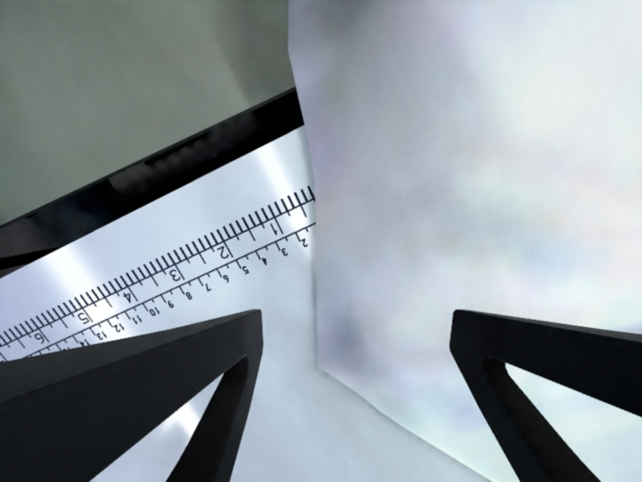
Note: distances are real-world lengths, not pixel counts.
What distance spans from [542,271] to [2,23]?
694 mm

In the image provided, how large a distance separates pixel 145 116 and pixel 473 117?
0.456 metres

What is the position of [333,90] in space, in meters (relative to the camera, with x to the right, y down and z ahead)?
(0.005, -0.057, 0.087)

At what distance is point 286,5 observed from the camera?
0.331 meters

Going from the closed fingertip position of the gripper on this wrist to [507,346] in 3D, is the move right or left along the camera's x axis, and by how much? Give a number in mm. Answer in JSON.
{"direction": "right", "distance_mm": 30}

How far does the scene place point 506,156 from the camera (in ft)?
0.299

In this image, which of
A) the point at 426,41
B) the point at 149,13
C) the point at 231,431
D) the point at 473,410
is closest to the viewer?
the point at 231,431

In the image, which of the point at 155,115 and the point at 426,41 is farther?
the point at 155,115

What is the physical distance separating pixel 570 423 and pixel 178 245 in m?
0.212

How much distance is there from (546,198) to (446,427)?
0.119 m

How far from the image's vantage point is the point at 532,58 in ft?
0.278

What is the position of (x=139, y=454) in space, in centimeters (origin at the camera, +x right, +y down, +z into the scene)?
(-9.9, 11.6, 12.4)

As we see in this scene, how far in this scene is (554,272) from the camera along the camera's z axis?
0.100 m

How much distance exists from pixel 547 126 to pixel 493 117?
2.2 cm

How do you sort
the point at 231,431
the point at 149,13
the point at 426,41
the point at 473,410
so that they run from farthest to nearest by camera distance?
the point at 149,13, the point at 473,410, the point at 426,41, the point at 231,431

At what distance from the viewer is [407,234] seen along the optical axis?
0.097m

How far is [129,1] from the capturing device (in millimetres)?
329

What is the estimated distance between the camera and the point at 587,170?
9.2 cm

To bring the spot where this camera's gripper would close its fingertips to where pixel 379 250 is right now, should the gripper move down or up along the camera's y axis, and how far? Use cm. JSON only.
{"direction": "up", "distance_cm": 2.4}

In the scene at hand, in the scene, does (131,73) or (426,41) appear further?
(131,73)

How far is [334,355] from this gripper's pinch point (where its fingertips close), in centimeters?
4.5

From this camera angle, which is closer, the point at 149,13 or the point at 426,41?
the point at 426,41

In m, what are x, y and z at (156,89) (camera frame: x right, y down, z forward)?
(-0.253, -0.232, 0.352)

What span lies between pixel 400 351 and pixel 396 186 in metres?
0.077

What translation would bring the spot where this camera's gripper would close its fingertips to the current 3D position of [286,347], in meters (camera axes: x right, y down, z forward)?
(-0.028, 0.024, 0.039)

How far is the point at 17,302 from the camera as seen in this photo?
10.7 centimetres

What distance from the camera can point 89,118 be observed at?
35.9 cm
